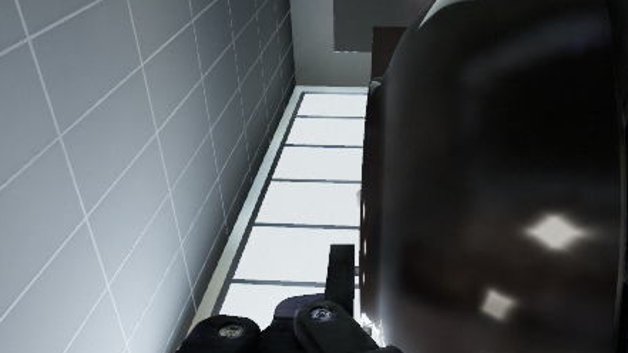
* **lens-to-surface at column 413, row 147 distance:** 15 cm.
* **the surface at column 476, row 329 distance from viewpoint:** 14 cm.
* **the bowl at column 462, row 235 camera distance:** 14 cm.
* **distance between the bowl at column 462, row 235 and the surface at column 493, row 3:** 7 cm.
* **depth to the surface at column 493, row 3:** 15 cm.
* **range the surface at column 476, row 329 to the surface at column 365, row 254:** 5 cm.
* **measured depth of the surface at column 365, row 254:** 18 cm.
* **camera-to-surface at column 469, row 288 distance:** 14 cm.
